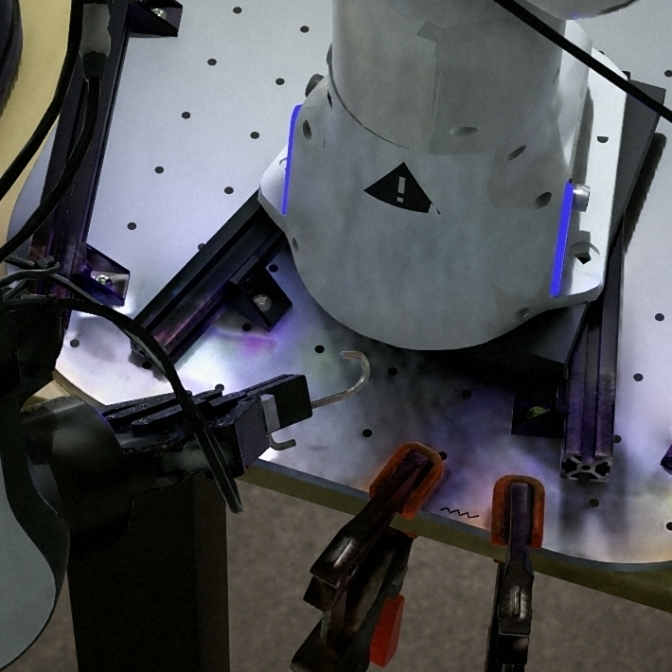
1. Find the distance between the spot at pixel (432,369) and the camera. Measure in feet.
5.0 ft
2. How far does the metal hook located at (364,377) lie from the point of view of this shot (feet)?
4.9 ft
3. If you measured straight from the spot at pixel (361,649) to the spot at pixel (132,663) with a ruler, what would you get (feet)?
1.2 ft
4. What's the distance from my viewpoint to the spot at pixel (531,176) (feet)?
4.7 ft
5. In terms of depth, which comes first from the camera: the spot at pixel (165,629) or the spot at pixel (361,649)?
the spot at pixel (361,649)
